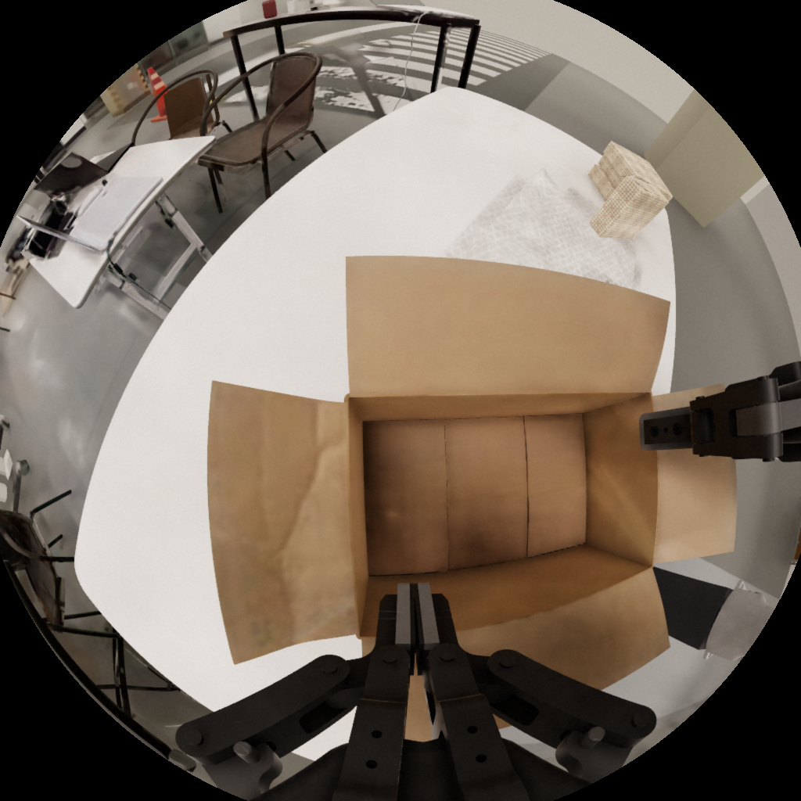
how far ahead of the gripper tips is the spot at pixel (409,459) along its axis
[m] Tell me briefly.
That'd be 0.141 m.
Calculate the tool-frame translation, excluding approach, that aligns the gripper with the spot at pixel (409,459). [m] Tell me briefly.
The gripper should go 0.002 m right and 0.027 m up.
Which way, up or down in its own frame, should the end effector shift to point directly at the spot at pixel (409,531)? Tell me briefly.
Go down.
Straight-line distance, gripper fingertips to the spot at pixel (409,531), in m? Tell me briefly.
That's about 0.128 m.
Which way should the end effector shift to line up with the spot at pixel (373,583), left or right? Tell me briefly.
It's left for the spot at pixel (373,583).
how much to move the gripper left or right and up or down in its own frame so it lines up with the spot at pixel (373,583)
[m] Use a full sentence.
It's 0.028 m left and 0.069 m down in the gripper's frame.
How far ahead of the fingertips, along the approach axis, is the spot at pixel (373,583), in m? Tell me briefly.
I'd say 0.097 m.
